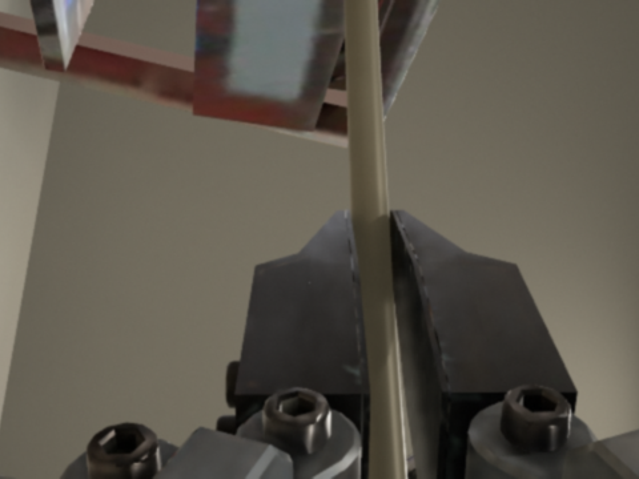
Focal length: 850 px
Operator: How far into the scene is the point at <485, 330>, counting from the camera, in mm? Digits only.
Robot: 84
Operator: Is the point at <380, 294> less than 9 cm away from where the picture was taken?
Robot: no
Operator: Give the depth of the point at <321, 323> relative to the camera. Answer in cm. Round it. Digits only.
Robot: 9
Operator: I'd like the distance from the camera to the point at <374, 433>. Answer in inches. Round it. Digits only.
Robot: 5
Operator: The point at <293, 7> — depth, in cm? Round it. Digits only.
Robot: 69
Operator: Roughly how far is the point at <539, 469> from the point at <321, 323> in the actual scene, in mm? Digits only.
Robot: 29
